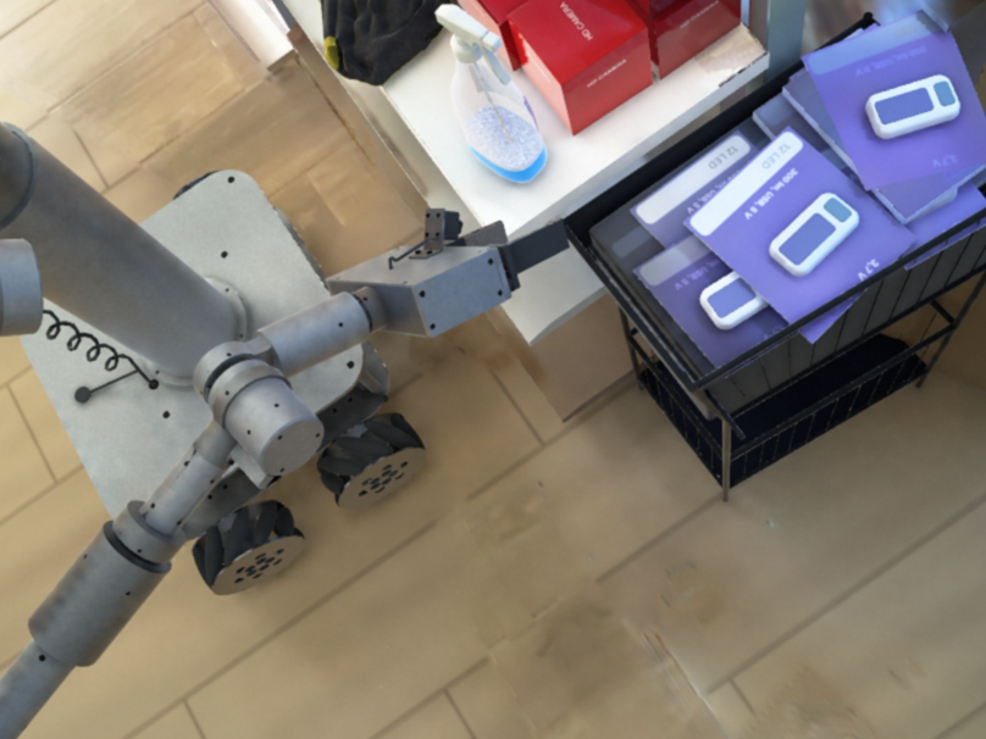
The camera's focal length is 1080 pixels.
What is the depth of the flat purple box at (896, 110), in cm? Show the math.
Actual span ~ 14.8 cm
Edge pixels: (839, 134), (971, 80)
Apparent span = sqrt((971 - 839)**2 + (134 - 80)**2) = 143 px
Depth = focal length * actual span / apparent span = 1080 * 14.8 / 143 = 111.8 cm
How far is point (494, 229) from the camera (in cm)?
98.8
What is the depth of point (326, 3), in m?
1.301
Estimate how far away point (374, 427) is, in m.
1.807
